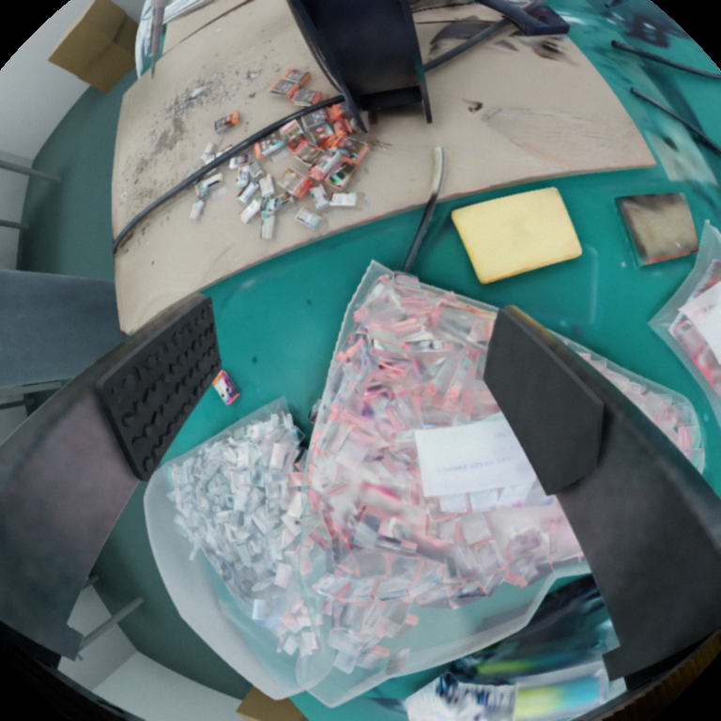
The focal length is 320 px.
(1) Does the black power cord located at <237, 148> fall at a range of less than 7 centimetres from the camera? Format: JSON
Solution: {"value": false}
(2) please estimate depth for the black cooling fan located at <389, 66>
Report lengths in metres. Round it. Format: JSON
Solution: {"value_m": 0.09}
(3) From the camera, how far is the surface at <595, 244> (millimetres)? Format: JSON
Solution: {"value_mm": 133}
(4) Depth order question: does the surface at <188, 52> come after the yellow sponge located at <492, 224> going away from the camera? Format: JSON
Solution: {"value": true}
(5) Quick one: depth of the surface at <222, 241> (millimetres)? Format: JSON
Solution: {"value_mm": 175}
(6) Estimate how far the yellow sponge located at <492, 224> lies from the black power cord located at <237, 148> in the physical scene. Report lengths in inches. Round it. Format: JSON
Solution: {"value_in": 6}
